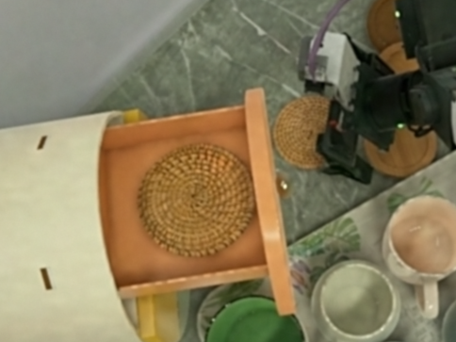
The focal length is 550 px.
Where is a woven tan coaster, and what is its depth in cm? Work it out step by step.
Location: (192, 187)
Opposite edges: (146, 230), (247, 169)
Size in pixels = √((247 − 146)² + (230 − 169)²) = 118 px
Actual size ≈ 10.8 cm
Depth = focal length × actual size ÷ size in pixels = 550 × 10.8 ÷ 118 = 50.3 cm
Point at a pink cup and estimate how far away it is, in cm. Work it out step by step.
Location: (431, 243)
Opposite edges: (406, 281), (448, 199)
Size in pixels = √((448 − 406)² + (281 − 199)²) = 92 px
Actual size ≈ 10.3 cm
Depth = focal length × actual size ÷ size in pixels = 550 × 10.3 ÷ 92 = 61.6 cm
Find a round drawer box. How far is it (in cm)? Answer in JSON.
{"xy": [67, 247], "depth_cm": 43.9}
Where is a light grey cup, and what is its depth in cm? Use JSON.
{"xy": [341, 305], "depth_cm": 64.8}
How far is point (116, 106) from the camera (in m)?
0.741
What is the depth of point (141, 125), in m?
0.498
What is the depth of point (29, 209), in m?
0.442
